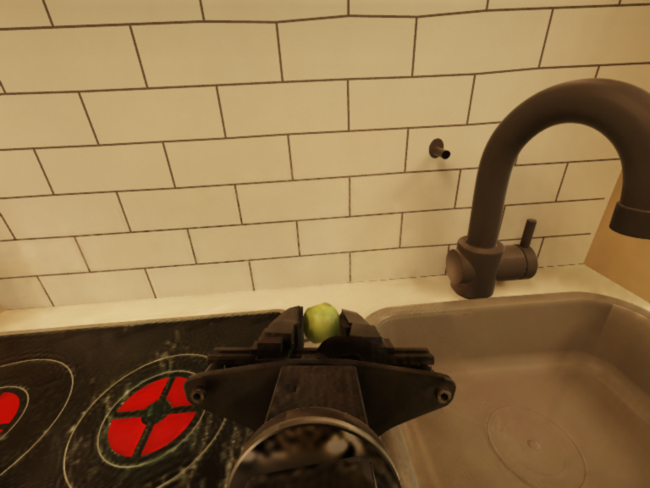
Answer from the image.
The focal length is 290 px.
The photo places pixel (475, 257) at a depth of 0.249 meters.
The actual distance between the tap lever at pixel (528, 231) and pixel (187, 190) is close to 0.297 meters.
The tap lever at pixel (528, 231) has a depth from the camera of 0.256 meters.
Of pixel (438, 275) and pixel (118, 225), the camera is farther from pixel (438, 275).
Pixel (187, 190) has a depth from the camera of 0.250 meters.
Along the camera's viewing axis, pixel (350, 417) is 0.070 meters out.
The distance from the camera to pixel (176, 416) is 0.178 meters.
